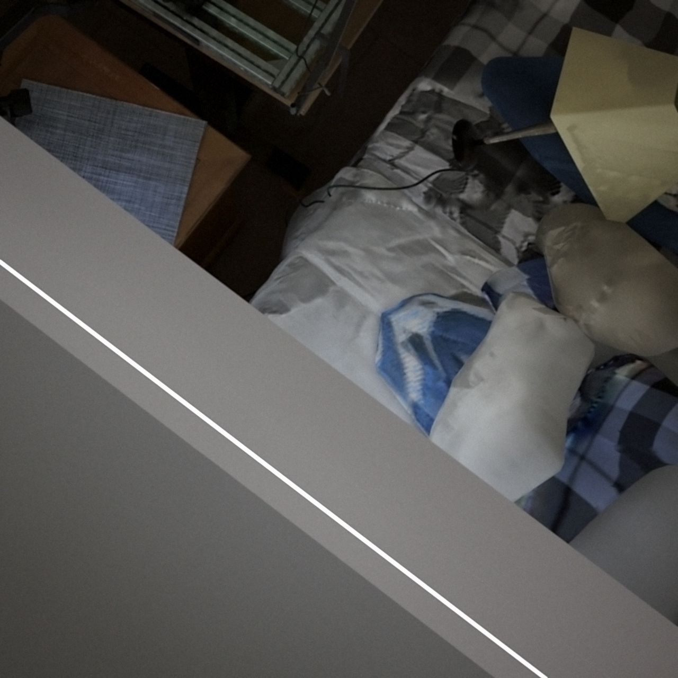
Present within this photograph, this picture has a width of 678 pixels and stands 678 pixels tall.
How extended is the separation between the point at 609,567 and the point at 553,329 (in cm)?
57.5

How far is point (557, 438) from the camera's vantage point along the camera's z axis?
2.14 metres

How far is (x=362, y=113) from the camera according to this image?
3.20 metres

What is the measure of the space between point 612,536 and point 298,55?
1294 millimetres

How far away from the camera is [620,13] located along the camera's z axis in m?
2.54

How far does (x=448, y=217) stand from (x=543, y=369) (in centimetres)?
47.3

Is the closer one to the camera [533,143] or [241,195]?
[533,143]

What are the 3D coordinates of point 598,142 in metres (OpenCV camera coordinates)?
(0.530, -0.401, 2.142)

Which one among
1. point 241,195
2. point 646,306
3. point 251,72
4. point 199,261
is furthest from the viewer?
point 241,195

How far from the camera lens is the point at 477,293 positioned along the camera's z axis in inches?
95.87

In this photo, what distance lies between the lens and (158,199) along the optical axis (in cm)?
245.7

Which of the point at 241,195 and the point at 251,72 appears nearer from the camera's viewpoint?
the point at 251,72

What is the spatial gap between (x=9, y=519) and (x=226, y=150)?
1.68m

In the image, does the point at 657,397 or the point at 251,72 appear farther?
the point at 251,72

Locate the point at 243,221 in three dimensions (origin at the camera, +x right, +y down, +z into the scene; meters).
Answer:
(-0.274, -0.340, 3.022)

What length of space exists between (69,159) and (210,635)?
1.77m

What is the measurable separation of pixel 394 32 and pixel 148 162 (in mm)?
1133

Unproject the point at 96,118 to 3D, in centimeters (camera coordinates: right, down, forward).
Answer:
(-57.5, -52.2, 248.1)

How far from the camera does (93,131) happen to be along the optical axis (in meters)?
2.48

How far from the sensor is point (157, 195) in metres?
2.46

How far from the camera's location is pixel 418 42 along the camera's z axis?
3.25 m

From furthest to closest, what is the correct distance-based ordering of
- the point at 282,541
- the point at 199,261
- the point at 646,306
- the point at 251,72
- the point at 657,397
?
the point at 199,261, the point at 251,72, the point at 657,397, the point at 646,306, the point at 282,541

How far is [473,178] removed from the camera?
2.46 meters
